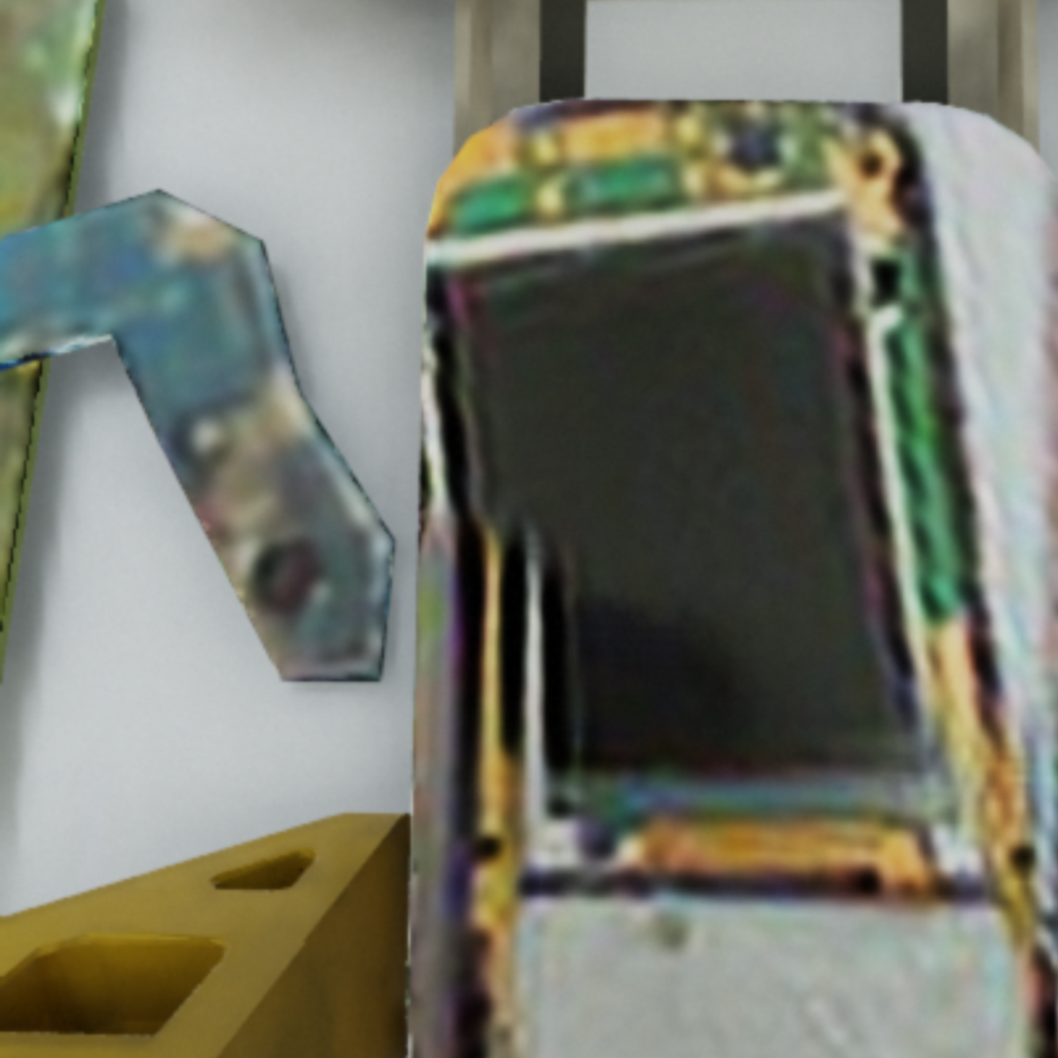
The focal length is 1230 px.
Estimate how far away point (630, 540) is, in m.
0.093
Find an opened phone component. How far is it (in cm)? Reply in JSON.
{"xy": [698, 959], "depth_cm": 9.1}
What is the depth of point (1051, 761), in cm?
9.1
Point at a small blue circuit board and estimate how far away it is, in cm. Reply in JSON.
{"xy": [203, 398], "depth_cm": 10.6}
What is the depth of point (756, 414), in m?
0.093
